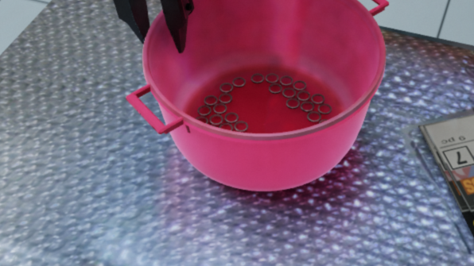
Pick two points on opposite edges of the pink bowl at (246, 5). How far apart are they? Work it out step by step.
True size ≈ 16.6 cm
Edges: (146, 34), (368, 106)
Size in the image = sqrt((368 - 146)^2 + (106 - 34)^2) = 233 px
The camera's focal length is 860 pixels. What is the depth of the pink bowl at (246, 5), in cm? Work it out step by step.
Distance from the camera = focal length * true size / size in the image = 860 * 16.6 / 233 = 61.3 cm
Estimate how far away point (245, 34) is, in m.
0.678
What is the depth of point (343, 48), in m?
0.648
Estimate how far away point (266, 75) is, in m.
0.685
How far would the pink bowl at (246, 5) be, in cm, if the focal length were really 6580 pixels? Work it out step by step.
Distance from the camera = focal length * true size / size in the image = 6580 * 16.6 / 233 = 468.8 cm
